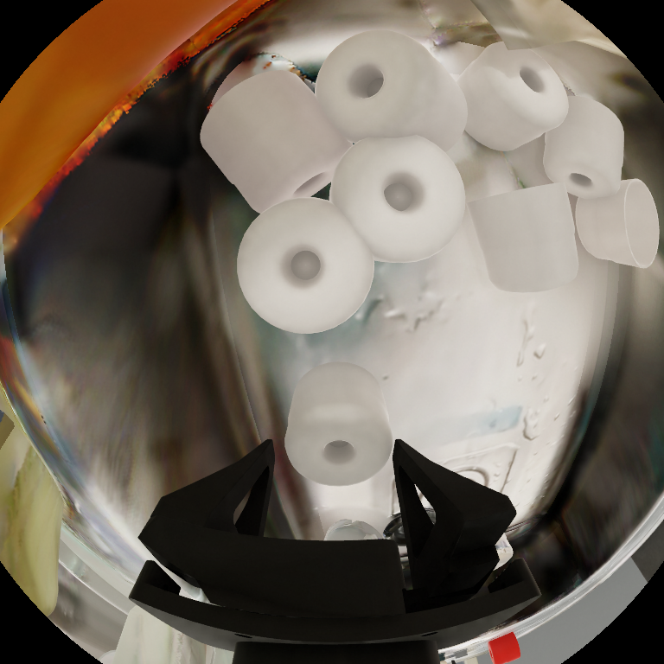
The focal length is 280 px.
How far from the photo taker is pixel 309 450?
0.13 m

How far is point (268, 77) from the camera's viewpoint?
0.08 metres

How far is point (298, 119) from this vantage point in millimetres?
87

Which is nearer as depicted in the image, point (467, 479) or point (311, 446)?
point (467, 479)

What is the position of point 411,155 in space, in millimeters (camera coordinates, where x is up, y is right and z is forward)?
(69, 31, 91)

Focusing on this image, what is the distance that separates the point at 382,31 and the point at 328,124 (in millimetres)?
50

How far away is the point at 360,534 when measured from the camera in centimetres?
22.5

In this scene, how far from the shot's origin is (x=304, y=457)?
0.13 meters

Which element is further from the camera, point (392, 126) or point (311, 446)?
point (311, 446)

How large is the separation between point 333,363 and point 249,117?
140mm

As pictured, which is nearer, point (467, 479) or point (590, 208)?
point (467, 479)

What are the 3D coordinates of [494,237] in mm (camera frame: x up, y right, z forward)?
(47, 80, 116)

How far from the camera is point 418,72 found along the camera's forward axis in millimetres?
65

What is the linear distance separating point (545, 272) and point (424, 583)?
14.6 cm

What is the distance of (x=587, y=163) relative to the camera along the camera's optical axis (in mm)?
89

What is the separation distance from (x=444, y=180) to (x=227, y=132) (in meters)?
0.09

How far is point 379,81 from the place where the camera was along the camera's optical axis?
0.280 feet
